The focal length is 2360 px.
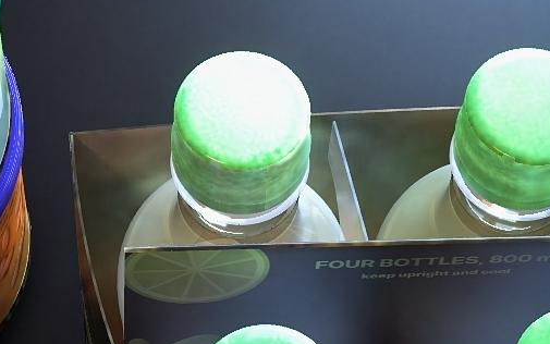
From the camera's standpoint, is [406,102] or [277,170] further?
[406,102]

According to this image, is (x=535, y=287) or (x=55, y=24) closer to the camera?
(x=535, y=287)

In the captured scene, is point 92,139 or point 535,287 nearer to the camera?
point 535,287

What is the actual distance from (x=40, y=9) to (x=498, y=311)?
221mm

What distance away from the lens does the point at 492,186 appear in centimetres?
43.4

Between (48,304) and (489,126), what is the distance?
7.55 inches

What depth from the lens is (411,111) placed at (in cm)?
49.1

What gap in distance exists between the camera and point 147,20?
62.7 cm

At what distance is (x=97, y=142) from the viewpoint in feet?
1.605

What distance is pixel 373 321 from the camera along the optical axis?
1.459 ft

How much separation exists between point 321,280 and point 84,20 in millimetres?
215

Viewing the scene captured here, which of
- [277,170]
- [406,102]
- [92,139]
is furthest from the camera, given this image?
[406,102]

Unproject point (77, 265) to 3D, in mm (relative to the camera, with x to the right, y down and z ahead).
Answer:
(-49, 23, 593)

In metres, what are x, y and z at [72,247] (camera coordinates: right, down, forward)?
(-0.051, 0.019, 0.595)

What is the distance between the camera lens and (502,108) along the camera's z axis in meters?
0.428

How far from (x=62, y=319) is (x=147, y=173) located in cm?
9.4

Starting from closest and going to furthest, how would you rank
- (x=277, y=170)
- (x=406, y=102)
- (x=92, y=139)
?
(x=277, y=170), (x=92, y=139), (x=406, y=102)

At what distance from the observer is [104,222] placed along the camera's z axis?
0.521m

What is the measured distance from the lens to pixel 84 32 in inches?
24.57

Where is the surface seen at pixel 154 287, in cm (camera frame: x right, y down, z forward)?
(-2.2, 2.1, 42.7)

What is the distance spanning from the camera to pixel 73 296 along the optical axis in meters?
0.589

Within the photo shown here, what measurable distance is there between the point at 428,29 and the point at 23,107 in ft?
0.358

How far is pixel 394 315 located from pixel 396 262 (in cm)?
2.2
